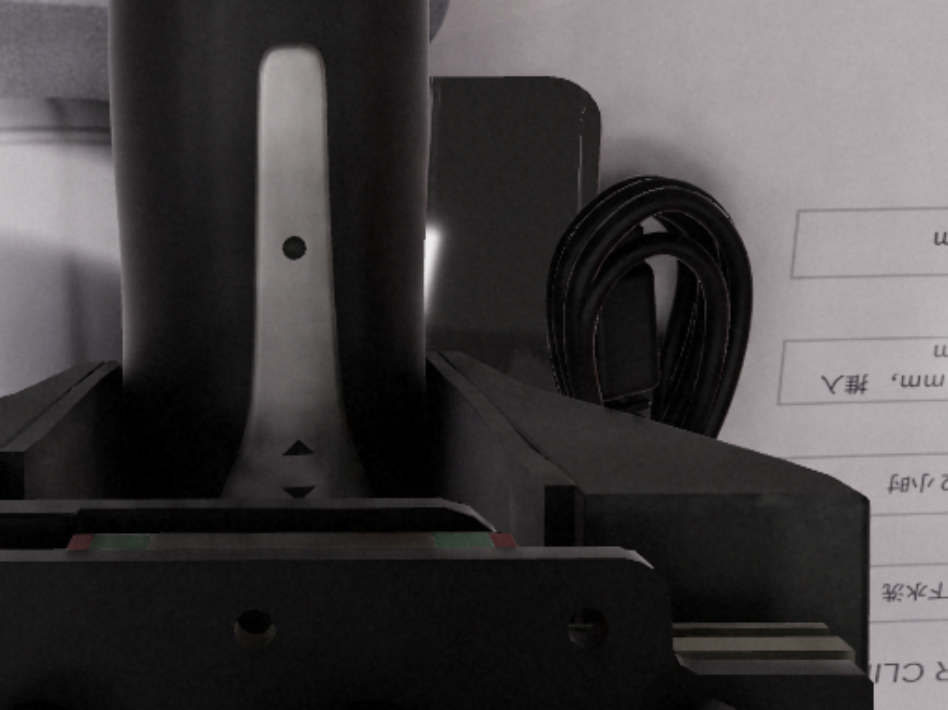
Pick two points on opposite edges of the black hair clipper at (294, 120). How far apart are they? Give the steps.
Physical span ≈ 3.2 cm
Edge pixels: (109, 120), (428, 120)
Apparent span = 428 - 109 = 319 px
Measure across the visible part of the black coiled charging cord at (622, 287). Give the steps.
Physical span ≈ 2.9 cm
Edge pixels: (550, 267), (750, 324)
Apparent span = √((750 - 550)² + (324 - 267)²) = 208 px
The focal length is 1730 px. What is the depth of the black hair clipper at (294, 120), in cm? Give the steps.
Distance = focal length × physical span / apparent span = 1730 × 3.2 / 319 = 17.4 cm
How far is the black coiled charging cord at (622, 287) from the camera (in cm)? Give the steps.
Distance = focal length × physical span / apparent span = 1730 × 2.9 / 208 = 24.1 cm
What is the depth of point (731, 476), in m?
0.128
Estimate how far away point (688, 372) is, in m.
0.243
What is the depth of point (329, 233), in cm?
16.5
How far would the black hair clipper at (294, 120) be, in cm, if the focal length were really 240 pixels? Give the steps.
Distance = focal length × physical span / apparent span = 240 × 3.2 / 319 = 2.4 cm
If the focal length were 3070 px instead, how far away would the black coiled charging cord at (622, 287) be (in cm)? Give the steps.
Distance = focal length × physical span / apparent span = 3070 × 2.9 / 208 = 42.8 cm
